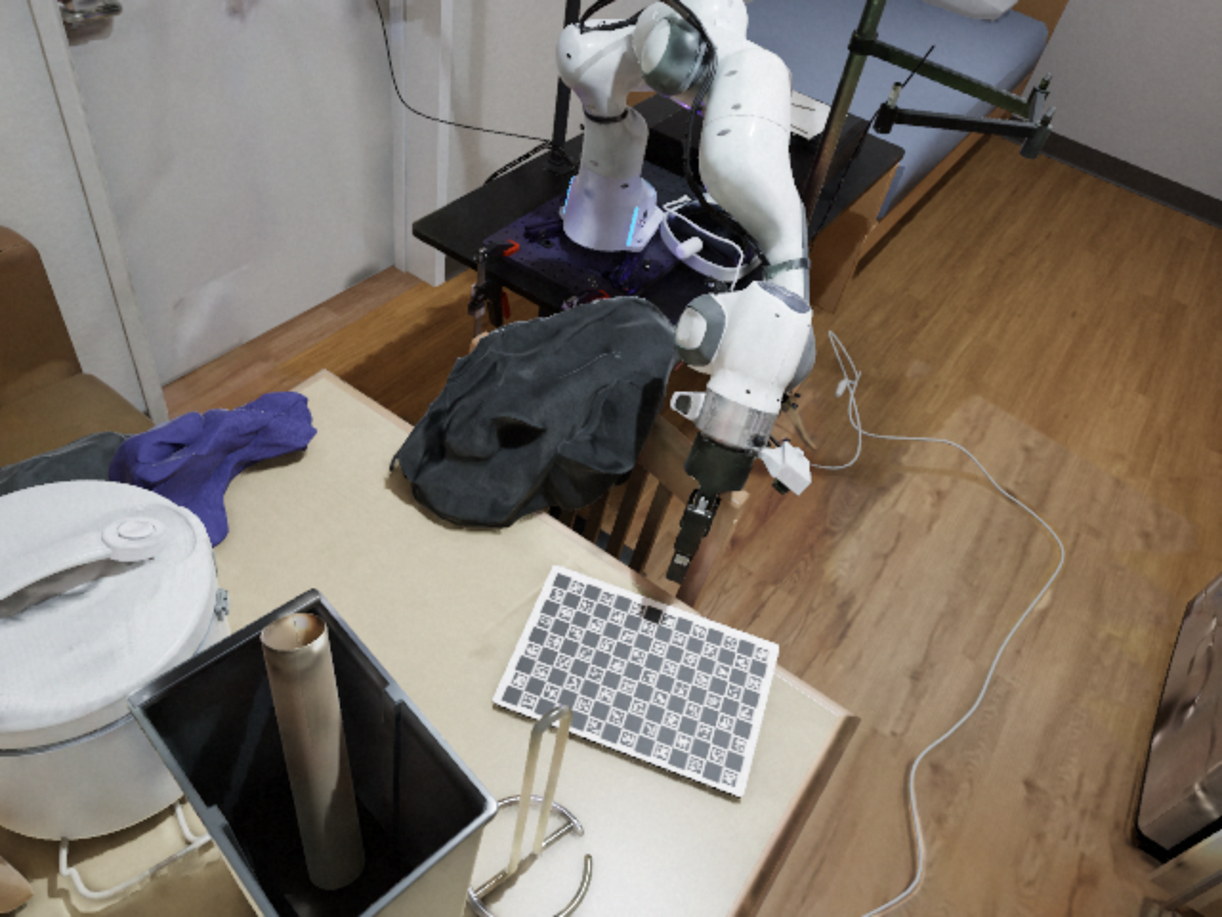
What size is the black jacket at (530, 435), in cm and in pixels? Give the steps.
Real span: about 37.7 cm
Edge pixels: (471, 527), (620, 296)
Span in pixels = sqrt((620 - 471)^2 + (527 - 296)^2) = 275 px
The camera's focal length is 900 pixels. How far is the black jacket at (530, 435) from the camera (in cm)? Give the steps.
Distance from the camera = focal length * real span / span in pixels = 900 * 37.7 / 275 = 123.4 cm
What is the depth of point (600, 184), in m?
1.595
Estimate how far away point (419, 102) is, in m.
2.422
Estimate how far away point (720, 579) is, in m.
2.193
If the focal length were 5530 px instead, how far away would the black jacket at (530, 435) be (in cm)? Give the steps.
Distance from the camera = focal length * real span / span in pixels = 5530 * 37.7 / 275 = 758.1 cm
